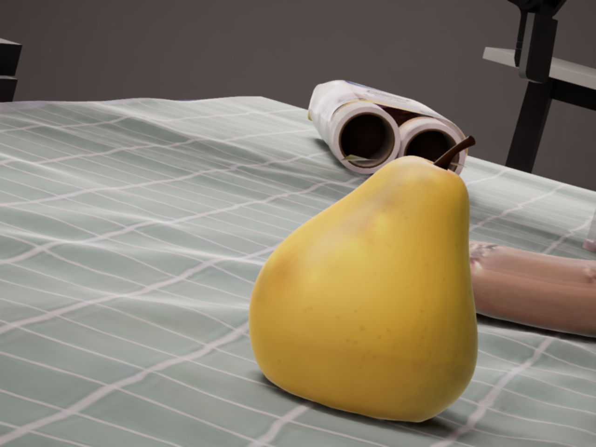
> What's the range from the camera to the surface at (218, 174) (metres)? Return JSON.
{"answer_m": 1.303}
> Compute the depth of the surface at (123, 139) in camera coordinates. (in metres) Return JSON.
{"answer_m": 1.348}
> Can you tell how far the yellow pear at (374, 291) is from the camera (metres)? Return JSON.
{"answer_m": 0.730}
